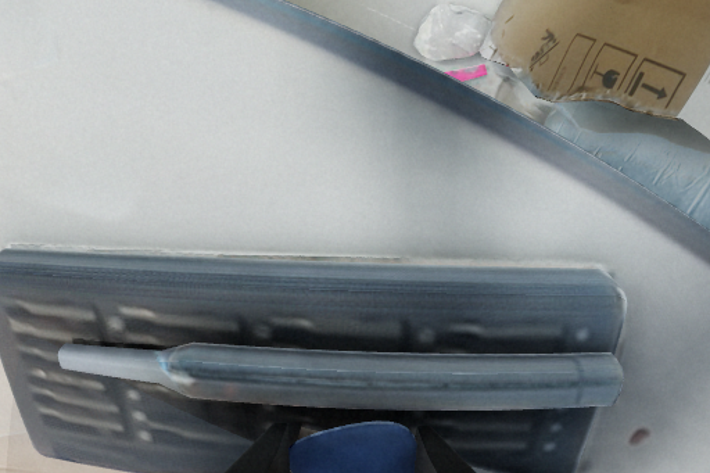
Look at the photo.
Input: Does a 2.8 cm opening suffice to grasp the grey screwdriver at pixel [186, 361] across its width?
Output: yes
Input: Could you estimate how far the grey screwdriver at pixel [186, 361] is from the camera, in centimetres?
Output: 10.5 cm
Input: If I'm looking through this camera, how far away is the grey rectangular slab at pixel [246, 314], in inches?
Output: 4.3 in
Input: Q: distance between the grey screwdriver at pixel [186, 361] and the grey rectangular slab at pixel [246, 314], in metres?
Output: 0.016 m
